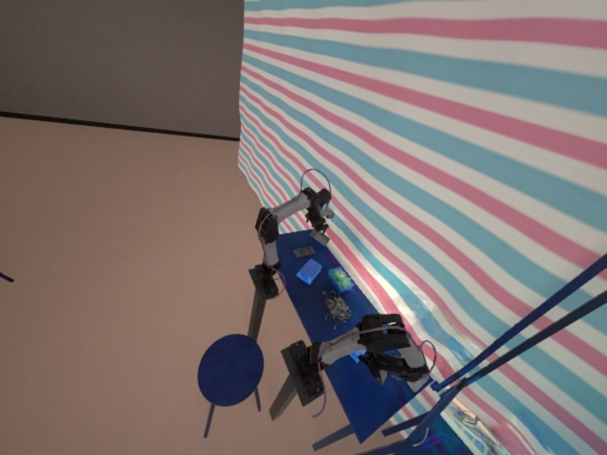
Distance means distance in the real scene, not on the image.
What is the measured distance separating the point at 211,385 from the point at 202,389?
0.119 ft

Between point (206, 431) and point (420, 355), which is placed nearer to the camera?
point (420, 355)

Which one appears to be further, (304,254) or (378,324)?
(304,254)

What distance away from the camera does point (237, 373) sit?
3.424 ft

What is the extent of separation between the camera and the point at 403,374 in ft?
2.462

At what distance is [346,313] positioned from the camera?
111.0cm

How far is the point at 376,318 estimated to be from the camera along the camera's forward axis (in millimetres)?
666

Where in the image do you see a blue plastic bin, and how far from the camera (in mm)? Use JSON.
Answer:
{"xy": [304, 276], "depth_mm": 1222}

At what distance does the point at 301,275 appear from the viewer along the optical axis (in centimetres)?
123.6

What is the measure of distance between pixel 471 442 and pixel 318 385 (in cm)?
62.8

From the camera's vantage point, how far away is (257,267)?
1.176 metres

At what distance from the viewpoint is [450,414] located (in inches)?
33.77

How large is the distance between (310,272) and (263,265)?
29.3cm

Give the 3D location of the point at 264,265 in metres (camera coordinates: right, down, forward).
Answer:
(-0.208, 0.203, 1.106)

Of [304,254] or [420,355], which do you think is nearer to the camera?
[420,355]

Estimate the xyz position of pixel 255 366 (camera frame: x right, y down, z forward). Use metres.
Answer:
(-0.248, 0.720, 1.084)

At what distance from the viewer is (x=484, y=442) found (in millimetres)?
813

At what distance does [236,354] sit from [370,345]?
805 mm
